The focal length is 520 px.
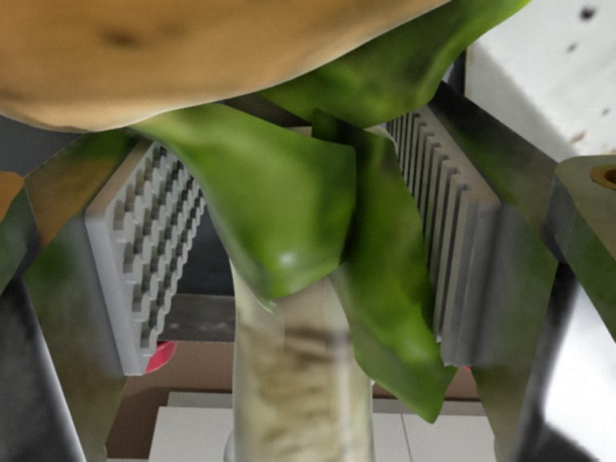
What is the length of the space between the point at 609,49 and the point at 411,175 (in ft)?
0.399

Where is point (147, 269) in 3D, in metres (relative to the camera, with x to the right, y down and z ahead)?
(-0.020, 0.005, 0.063)

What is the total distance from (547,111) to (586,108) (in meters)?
0.013

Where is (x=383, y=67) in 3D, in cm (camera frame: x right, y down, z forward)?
(1.0, -2.1, 6.8)

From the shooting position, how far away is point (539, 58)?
0.161 metres

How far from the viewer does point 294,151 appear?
2.49 inches

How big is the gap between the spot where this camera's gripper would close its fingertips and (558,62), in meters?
0.106

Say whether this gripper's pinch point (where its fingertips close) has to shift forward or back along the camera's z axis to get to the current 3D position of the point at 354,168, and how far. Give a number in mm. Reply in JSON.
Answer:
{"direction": "back", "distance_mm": 34}

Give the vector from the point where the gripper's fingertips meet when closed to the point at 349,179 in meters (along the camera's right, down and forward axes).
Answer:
(0.007, 0.011, -0.034)

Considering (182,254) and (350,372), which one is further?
(350,372)

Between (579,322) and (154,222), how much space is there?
46 mm

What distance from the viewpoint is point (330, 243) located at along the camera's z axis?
68 mm

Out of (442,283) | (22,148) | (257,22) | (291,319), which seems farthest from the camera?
(22,148)

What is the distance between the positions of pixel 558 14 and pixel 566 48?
0.011 meters

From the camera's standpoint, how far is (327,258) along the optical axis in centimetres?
6.9

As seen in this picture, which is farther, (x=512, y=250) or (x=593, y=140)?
(x=593, y=140)

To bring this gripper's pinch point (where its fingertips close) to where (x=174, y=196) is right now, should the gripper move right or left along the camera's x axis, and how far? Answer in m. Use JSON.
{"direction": "left", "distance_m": 0.017}

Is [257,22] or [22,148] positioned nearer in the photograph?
[257,22]

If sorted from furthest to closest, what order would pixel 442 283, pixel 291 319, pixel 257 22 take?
pixel 291 319 > pixel 442 283 > pixel 257 22

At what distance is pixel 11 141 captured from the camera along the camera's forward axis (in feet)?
0.553

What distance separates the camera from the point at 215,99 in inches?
2.02

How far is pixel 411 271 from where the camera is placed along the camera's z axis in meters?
0.065

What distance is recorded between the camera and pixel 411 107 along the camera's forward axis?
7.2cm

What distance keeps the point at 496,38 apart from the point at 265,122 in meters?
0.121

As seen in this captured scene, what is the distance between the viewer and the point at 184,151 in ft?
0.213

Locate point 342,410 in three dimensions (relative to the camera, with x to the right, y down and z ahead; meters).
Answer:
(0.007, 0.035, 0.103)

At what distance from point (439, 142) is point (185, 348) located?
1902 mm
